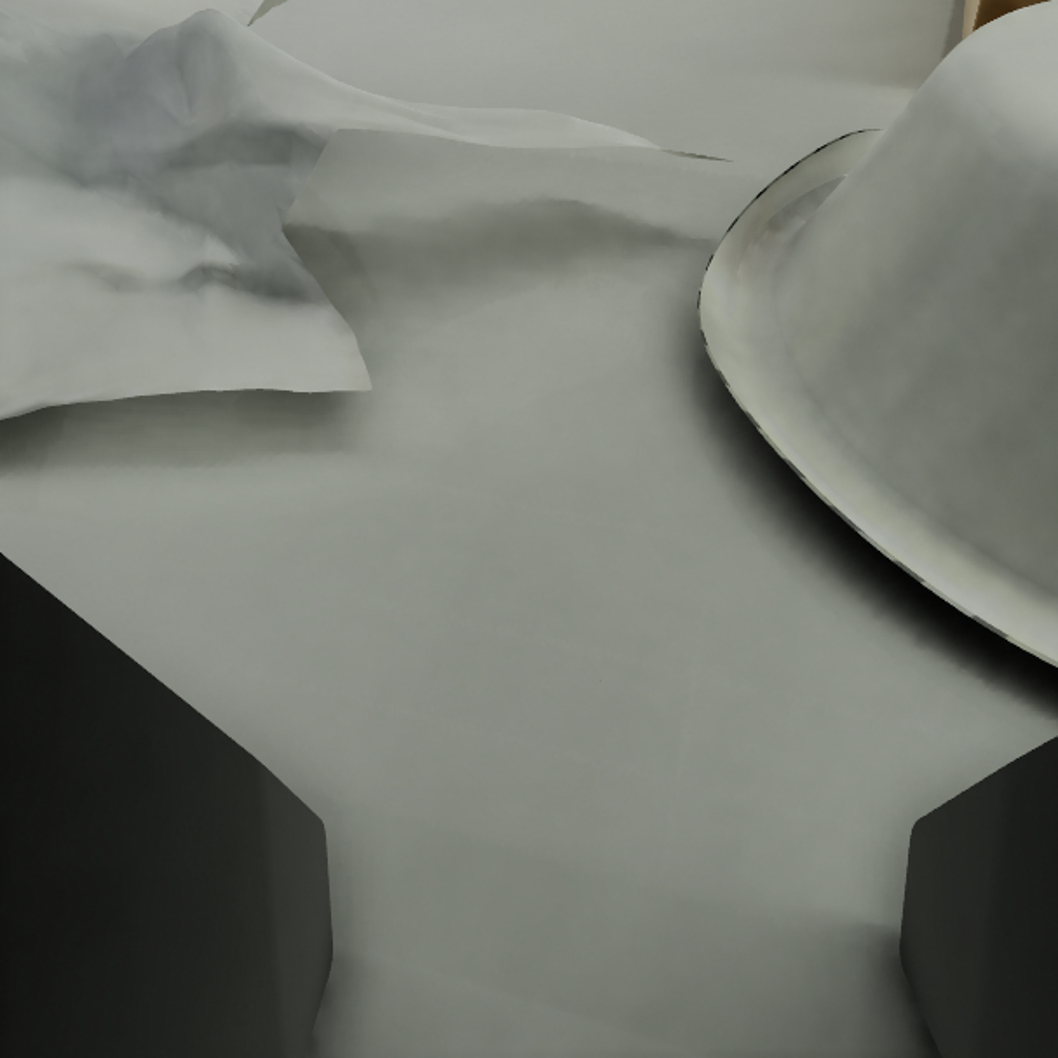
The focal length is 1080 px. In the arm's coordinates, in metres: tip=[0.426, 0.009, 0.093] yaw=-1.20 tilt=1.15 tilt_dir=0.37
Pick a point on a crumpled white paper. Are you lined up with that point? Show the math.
Crumpled white paper: pixel (136, 157)
Going straight down, the gripper lands at: (611, 926)
Gap right in the picture ~ -0.059 m
Gap up in the picture ~ 0.098 m
Picture right, in the arm's axes = (cos(yaw), sin(yaw)) = (cos(-1.20), sin(-1.20)) = (0.362, -0.932)
Picture up, in the arm's axes = (-sin(yaw), cos(yaw)) = (0.932, 0.362)
Move = gap right * picture right + gap up * picture up = -0.059 * (0.362, -0.932) + 0.098 * (0.932, 0.362) = (0.070, 0.090) m
Target = tip + move = (0.426, 0.009) + (0.070, 0.090) = (0.496, 0.099) m
Length of the move = sqrt(0.070**2 + 0.090**2) = 0.114 m
Lined up (within 0.02 m)? 0.114 >= 0.02, so no
